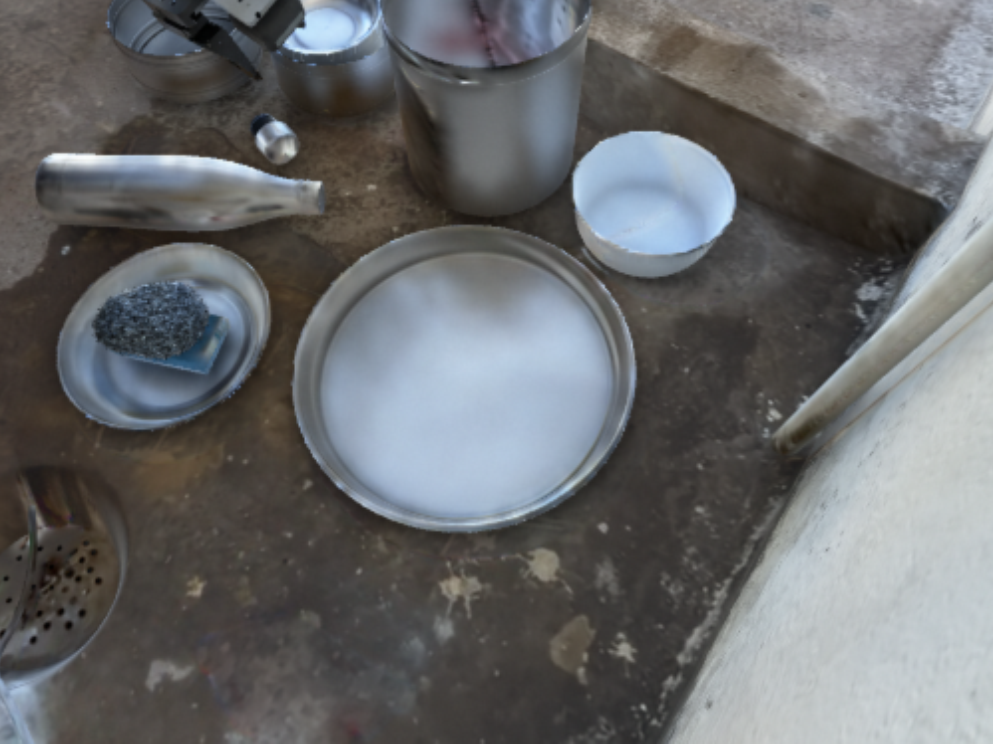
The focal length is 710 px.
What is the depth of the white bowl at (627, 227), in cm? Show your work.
Real span ~ 14.4 cm
Opposite edges: (573, 203), (735, 203)
Apparent span = 735 - 573 = 162 px
Depth = focal length * real span / apparent span = 710 * 14.4 / 162 = 63.1 cm
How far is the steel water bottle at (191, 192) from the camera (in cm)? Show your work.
Real span ~ 25.3 cm
Opposite edges: (36, 190), (324, 195)
Apparent span = sqrt((324 - 36)**2 + (195 - 190)**2) = 288 px
Depth = focal length * real span / apparent span = 710 * 25.3 / 288 = 62.4 cm
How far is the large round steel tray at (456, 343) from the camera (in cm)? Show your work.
Real span ~ 28.2 cm
Opposite edges: (293, 378), (634, 378)
Apparent span = 634 - 293 = 341 px
Depth = focal length * real span / apparent span = 710 * 28.2 / 341 = 58.7 cm
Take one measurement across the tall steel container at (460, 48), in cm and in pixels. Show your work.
Real span ~ 15.8 cm
Opposite edges: (392, 73), (583, 73)
Apparent span = 583 - 392 = 191 px
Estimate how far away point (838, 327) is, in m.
0.62
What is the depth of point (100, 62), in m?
0.79
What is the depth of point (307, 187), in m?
0.65
